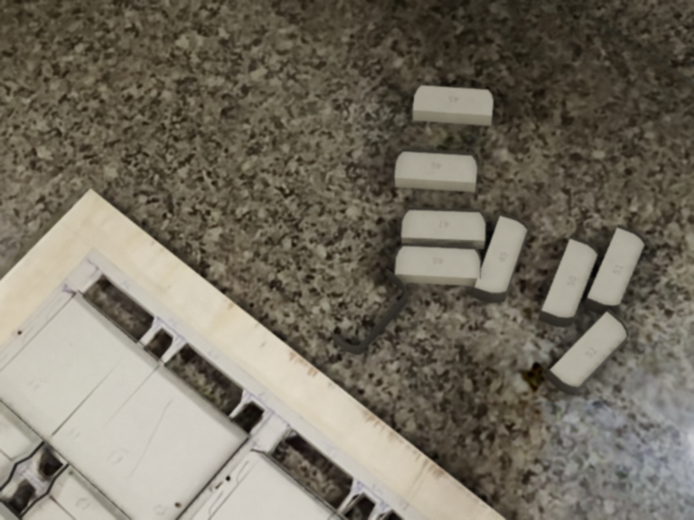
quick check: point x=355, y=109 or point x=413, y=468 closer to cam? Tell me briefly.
Point x=413, y=468 is closest.
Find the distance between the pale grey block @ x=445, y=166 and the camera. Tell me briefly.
The depth is 897mm.
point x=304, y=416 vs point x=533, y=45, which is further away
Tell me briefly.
Point x=533, y=45 is more distant.
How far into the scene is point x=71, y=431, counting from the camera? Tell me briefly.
835mm, roughly.
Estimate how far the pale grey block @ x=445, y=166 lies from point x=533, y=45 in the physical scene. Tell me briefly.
approx 151mm
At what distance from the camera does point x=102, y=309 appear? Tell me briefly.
It's roughly 891mm from the lens.
